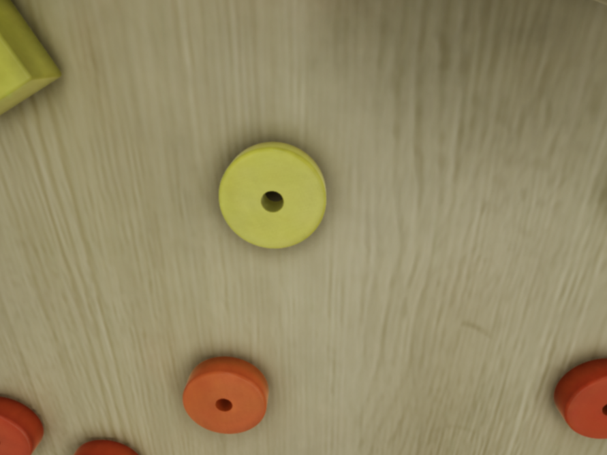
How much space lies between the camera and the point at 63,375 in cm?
18.6

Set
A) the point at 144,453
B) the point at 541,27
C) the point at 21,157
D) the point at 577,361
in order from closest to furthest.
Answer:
the point at 541,27 < the point at 21,157 < the point at 577,361 < the point at 144,453

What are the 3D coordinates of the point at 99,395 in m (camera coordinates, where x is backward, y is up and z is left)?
(-0.190, -0.079, 0.096)

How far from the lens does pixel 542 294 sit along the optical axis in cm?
15.8

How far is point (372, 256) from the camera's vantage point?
0.504ft

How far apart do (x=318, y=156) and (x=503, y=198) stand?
0.068m

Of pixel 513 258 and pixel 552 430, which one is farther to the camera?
pixel 552 430

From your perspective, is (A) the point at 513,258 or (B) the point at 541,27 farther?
(A) the point at 513,258

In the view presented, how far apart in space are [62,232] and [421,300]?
0.144 metres

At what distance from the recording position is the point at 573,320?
0.162 meters

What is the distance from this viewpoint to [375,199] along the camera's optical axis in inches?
5.67

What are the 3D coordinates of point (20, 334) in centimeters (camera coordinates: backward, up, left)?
(-17.7, -4.7, 12.5)

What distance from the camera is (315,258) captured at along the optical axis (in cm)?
15.5

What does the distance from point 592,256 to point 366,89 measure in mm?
106

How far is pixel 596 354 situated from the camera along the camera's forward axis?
6.65 inches

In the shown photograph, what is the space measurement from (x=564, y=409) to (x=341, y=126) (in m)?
0.151

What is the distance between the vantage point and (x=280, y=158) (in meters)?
0.128
